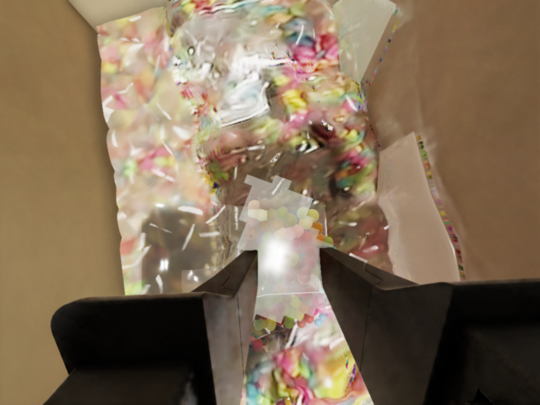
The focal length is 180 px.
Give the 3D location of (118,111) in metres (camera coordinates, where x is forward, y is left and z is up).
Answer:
(0.153, 0.132, 0.080)

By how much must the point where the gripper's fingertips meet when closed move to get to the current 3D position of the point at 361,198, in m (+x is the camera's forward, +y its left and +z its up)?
(0.049, -0.074, 0.034)

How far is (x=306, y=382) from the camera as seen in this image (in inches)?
4.42

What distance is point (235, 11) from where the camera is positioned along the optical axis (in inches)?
5.96

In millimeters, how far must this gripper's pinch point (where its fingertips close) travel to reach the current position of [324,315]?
63

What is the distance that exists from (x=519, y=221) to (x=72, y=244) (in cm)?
26.1

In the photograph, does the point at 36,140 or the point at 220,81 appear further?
the point at 220,81

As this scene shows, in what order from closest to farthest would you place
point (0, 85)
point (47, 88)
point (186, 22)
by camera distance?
point (0, 85) → point (47, 88) → point (186, 22)

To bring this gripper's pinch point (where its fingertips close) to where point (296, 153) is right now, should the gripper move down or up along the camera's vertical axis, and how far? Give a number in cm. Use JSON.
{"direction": "up", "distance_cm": 7.4}

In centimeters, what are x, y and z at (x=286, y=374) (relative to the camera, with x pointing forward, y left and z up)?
(11.9, -1.1, -11.7)

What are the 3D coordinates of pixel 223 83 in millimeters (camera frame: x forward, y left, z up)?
(153, 40, 104)

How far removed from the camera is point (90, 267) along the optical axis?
4.99 inches

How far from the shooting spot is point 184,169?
148 millimetres

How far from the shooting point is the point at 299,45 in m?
0.162

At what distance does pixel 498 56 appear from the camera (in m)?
0.086

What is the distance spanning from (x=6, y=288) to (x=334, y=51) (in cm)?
28.2

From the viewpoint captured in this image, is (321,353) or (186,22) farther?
(186,22)

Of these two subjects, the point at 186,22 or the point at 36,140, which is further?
the point at 186,22

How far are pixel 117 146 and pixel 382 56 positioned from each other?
23.8 cm

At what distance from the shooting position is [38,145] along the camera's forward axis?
0.107 meters

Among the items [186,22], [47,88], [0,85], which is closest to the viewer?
[0,85]

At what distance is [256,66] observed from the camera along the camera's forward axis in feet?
0.489

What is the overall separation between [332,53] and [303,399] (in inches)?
11.00

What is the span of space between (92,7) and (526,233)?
13.65 inches

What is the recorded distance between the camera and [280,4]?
6.33 inches

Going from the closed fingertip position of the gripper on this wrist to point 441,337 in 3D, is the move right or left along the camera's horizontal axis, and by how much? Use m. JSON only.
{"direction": "right", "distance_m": 0.028}

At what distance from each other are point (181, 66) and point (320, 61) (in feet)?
0.422
